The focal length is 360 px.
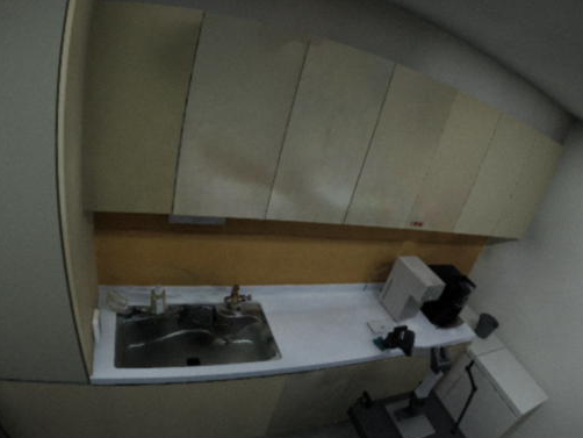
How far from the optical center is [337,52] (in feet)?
4.347

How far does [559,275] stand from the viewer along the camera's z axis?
6.927ft

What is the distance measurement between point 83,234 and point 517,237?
2.870 metres

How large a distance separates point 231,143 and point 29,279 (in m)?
0.932

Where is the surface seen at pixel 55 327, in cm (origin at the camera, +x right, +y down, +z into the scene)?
(-94.2, 40.8, 115.2)

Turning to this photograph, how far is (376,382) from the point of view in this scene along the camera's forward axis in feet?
7.054

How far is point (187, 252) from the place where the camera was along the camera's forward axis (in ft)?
6.270

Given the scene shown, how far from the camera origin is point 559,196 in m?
2.162

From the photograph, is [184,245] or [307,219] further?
[184,245]

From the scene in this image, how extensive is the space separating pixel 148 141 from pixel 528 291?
2786 millimetres

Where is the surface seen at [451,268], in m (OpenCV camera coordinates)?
(1.193, 0.357, 2.459)

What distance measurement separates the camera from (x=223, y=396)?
1691 millimetres

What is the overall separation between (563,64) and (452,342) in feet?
6.240

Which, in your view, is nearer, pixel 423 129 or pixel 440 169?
pixel 423 129

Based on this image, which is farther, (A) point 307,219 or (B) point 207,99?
(A) point 307,219

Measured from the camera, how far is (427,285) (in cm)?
202.0

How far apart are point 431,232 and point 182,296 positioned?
5.845 feet

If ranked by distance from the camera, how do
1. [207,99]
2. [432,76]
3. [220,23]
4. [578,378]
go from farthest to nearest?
[578,378]
[432,76]
[207,99]
[220,23]

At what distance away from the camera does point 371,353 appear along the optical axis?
193.4 cm

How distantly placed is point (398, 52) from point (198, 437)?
7.719 feet

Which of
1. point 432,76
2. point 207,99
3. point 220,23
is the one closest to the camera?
point 220,23

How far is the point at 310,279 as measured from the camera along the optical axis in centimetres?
231.6

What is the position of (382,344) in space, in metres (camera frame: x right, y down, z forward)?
(0.545, 0.739, 1.978)
